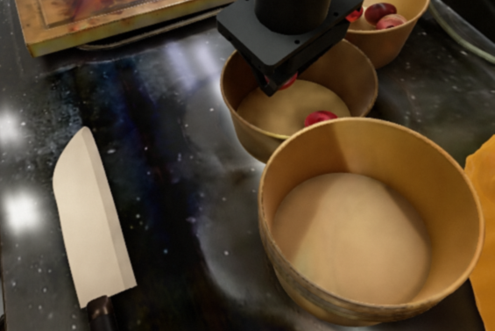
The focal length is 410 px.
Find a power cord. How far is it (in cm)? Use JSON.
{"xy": [446, 26], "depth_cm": 47.4}
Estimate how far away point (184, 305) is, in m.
0.332
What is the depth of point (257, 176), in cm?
39.5
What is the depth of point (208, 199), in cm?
38.5
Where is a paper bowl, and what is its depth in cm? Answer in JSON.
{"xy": [387, 196], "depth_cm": 33.8}
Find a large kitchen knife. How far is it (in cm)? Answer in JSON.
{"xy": [92, 211], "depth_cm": 38.2}
